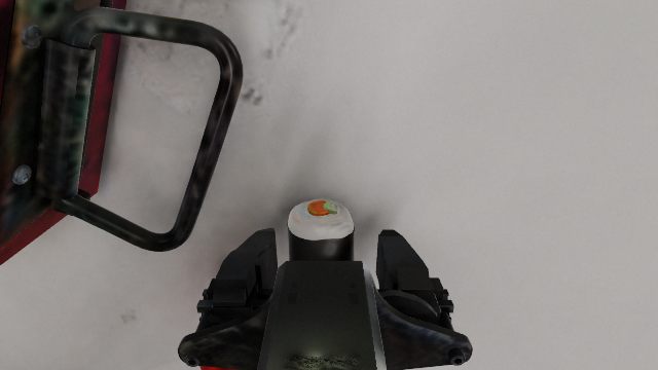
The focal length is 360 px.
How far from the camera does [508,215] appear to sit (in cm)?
20.9

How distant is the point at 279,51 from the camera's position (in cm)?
17.1

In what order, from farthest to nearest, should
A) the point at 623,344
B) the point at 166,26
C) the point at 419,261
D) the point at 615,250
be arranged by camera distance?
the point at 623,344, the point at 615,250, the point at 419,261, the point at 166,26

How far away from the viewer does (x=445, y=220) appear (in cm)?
21.0

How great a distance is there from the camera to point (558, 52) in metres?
0.17

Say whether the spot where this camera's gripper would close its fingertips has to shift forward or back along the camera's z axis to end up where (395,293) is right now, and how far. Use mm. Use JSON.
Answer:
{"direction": "back", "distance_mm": 58}

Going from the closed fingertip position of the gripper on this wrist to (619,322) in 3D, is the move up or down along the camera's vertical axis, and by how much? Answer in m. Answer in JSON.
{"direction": "down", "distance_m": 0.060}

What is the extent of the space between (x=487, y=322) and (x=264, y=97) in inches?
8.02

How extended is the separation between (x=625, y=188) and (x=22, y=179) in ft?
0.94

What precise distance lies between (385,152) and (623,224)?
0.492 feet

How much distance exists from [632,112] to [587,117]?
2.3 cm

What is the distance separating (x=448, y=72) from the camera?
0.17m

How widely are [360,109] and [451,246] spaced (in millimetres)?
101

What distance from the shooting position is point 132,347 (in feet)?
0.82

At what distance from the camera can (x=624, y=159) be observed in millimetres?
195

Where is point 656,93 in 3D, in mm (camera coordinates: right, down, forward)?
(164, -46, 181)

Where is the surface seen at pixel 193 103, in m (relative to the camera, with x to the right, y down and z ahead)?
(-0.067, -0.041, 0.180)

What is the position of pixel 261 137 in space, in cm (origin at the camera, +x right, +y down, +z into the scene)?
(-3.5, -2.5, 18.8)

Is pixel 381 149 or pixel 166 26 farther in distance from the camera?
pixel 381 149

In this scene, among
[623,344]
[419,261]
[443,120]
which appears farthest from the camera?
[623,344]

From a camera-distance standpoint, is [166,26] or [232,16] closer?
[166,26]

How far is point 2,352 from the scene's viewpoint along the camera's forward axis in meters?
0.25

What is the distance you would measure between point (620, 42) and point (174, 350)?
316 mm

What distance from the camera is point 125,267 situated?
0.725 feet

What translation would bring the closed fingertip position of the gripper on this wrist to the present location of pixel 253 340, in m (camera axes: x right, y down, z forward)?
(-0.024, 0.021, -0.062)

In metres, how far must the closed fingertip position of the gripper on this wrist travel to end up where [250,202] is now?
0.05

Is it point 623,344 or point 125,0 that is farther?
point 623,344
